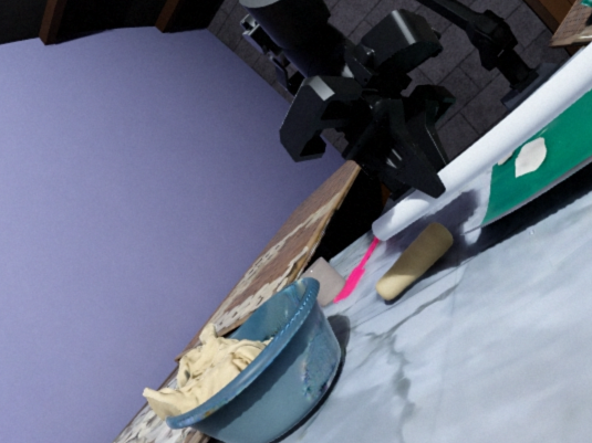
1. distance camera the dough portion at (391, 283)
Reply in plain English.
About 34.9 cm from the camera.
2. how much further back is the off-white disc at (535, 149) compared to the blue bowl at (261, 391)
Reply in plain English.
Depth difference is 6.3 cm.
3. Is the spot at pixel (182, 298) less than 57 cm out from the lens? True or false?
False.
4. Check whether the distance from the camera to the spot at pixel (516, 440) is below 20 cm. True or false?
True.
